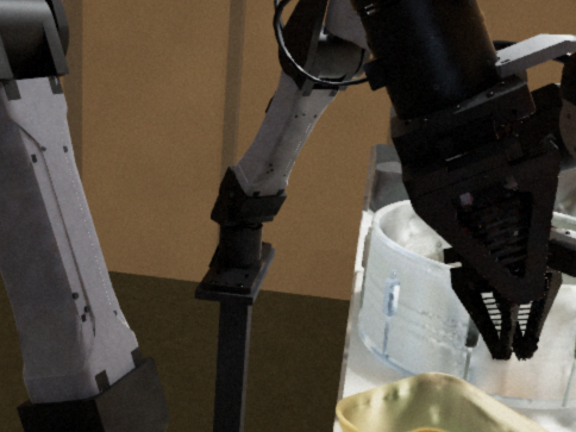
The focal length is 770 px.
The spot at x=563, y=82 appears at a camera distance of 38 cm.
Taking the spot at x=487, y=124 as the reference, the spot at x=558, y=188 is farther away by 112 cm.
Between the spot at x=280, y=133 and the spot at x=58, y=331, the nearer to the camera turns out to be the spot at x=58, y=331.
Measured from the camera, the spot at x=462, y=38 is 36 cm away.
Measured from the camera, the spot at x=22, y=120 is 46 cm away.
